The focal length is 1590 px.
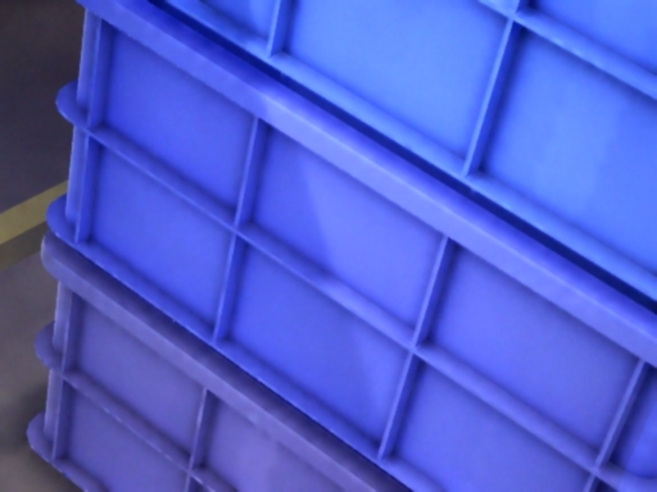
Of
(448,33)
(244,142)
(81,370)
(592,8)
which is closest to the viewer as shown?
(592,8)

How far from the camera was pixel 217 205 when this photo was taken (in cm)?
100.8

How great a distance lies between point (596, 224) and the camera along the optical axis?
2.730 feet

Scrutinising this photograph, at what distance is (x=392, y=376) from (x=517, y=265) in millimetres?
152

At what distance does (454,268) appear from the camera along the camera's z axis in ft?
2.98

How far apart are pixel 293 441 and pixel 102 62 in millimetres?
276

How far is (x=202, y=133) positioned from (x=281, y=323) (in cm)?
13.3

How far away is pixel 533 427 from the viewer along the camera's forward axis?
909 mm

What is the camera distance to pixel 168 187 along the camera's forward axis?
1018 millimetres

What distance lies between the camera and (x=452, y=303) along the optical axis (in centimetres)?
92.2

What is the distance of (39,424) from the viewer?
1.28 m

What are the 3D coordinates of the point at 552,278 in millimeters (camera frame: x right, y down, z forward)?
(119, 17, 850)

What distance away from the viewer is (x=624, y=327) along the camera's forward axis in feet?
2.73

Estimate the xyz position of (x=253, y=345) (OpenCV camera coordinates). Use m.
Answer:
(-0.050, 0.066, 1.052)

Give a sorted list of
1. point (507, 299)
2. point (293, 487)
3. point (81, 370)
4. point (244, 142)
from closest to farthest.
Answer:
point (507, 299) < point (244, 142) < point (293, 487) < point (81, 370)

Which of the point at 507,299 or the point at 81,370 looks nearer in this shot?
the point at 507,299

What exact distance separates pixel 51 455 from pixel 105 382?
0.11 m

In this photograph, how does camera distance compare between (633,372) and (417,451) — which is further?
(417,451)

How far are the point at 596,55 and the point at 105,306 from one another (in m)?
0.46

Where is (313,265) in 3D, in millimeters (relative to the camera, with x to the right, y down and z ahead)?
(-9, 12, 980)

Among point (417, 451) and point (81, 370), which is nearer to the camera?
point (417, 451)

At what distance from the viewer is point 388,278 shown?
0.95m

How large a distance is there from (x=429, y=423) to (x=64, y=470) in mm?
387
